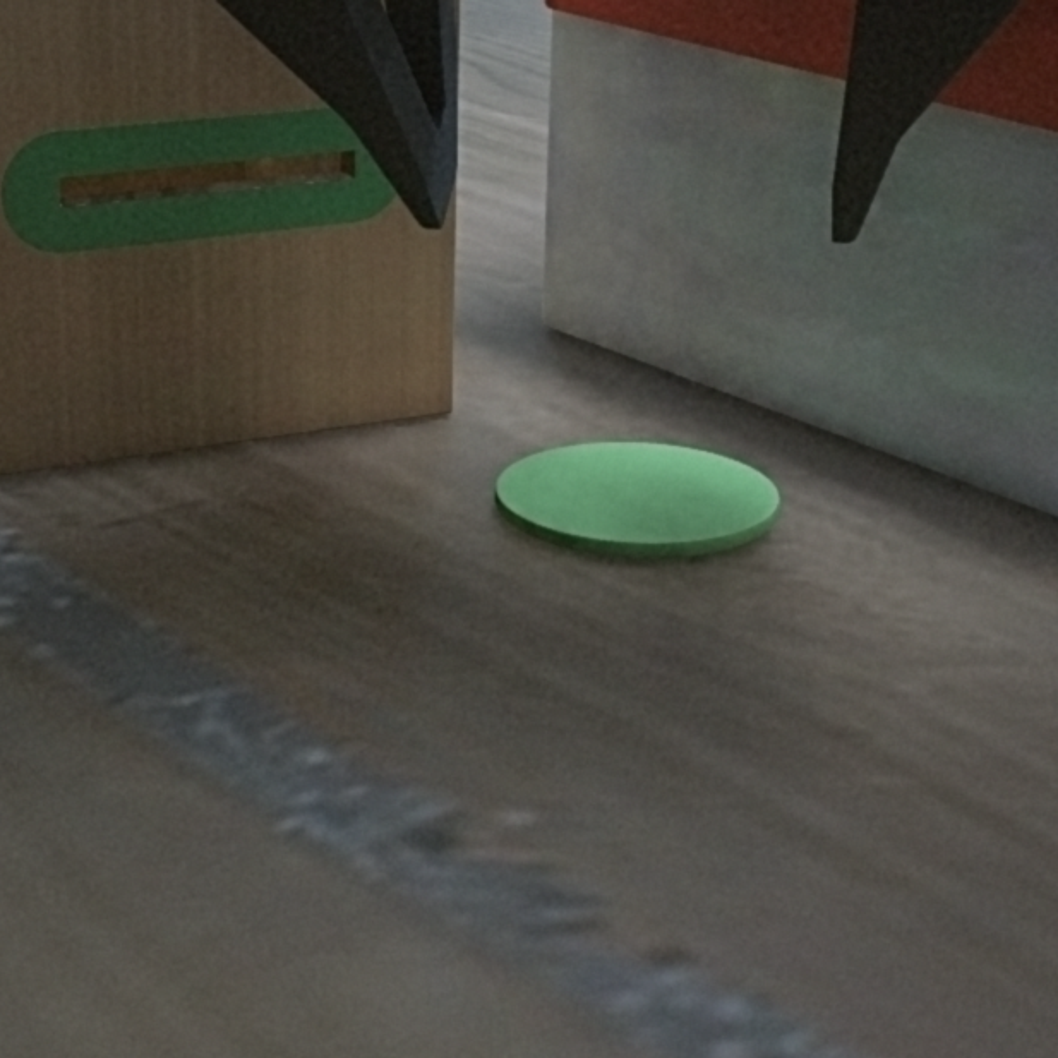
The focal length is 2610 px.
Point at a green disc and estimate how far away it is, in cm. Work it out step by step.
Pixel: (616, 513)
Edges: (495, 499), (780, 499)
Size in the image = 780 - 495 = 285 px
Real size ≈ 4.3 cm
Depth = focal length * real size / size in the image = 2610 * 4.3 / 285 = 39.4 cm
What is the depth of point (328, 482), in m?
0.409
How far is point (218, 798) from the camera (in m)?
0.311
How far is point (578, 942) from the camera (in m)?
0.282
